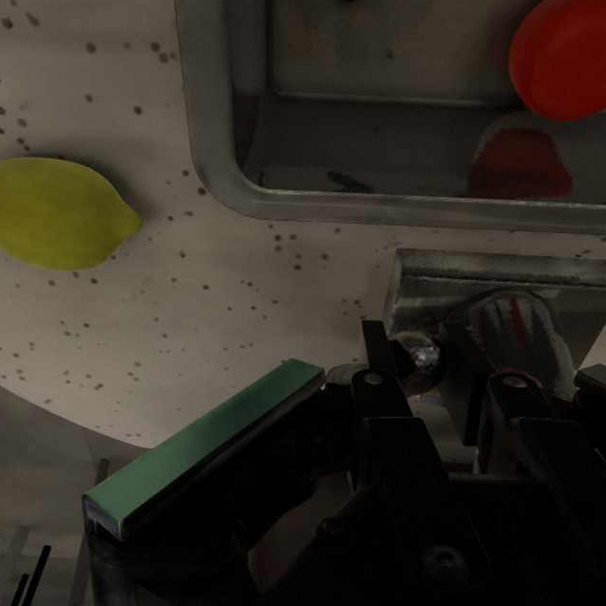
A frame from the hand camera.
| lens-to-yellow toy lemon at column 68, row 219 distance | 17.8 centimeters |
| the point at column 473, row 276 depth value | 21.0 centimeters |
| depth difference (the point at column 438, row 30 farther than the point at column 245, row 60) | 3.3 centimeters |
| the point at column 485, row 323 distance from lens | 20.1 centimeters |
| distance camera to the point at column 550, row 265 | 21.8 centimeters |
| lens-to-point at column 48, row 522 distance | 165.8 centimeters |
| the point at column 290, row 431 observed depth | 11.0 centimeters |
